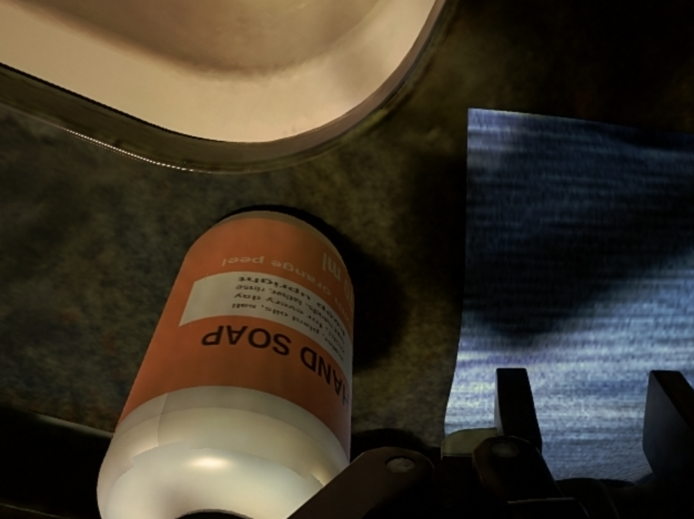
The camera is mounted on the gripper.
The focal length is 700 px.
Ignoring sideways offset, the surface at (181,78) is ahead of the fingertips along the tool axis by 126 millimetres.
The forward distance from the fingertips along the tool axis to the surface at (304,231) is 95 millimetres.
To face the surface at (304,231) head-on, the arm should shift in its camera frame up.
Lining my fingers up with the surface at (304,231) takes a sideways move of 85 millimetres left.
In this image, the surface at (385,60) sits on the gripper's left.
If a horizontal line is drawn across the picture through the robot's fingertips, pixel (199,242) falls above it.
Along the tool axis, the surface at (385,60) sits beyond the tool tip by 124 millimetres.
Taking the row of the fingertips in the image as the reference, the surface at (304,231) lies above it.
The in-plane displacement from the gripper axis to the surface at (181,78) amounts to 135 millimetres left and 77 millimetres up.
